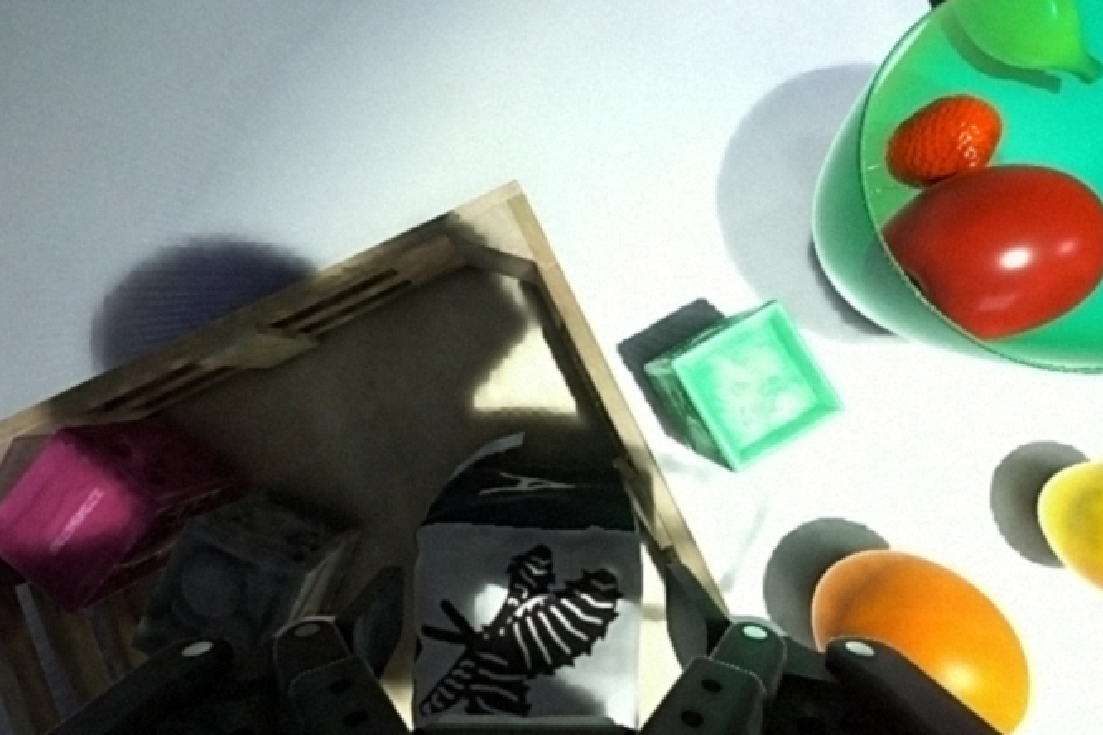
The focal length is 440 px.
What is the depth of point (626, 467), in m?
0.203
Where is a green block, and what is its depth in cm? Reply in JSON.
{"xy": [714, 373], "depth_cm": 18.7}
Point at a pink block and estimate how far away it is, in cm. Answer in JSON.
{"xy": [113, 510], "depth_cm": 18.4}
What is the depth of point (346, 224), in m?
0.246
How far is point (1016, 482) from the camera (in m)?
0.231
